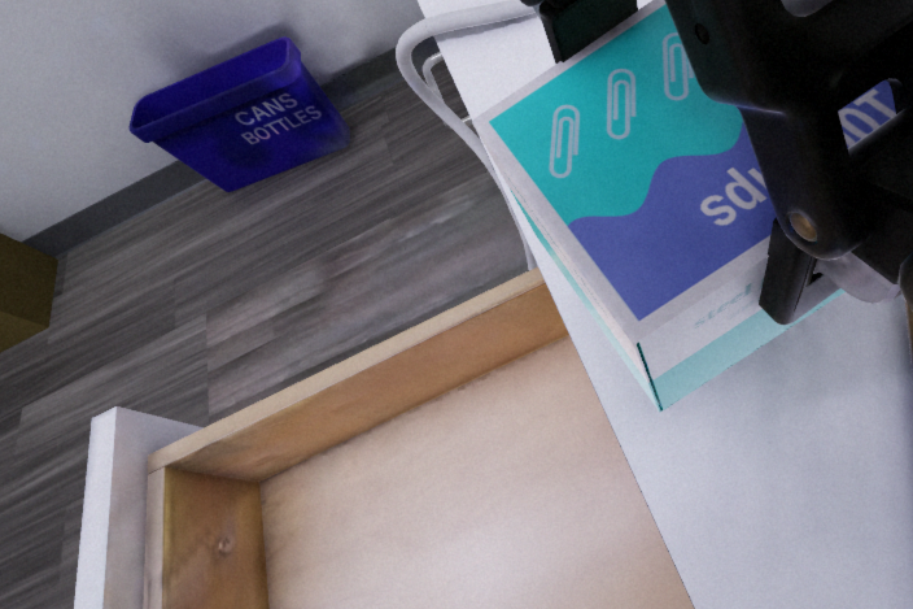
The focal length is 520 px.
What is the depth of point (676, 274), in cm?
9.4
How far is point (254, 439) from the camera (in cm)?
33.5
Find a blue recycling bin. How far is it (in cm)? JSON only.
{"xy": [214, 116], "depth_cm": 142.6}
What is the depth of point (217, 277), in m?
1.535
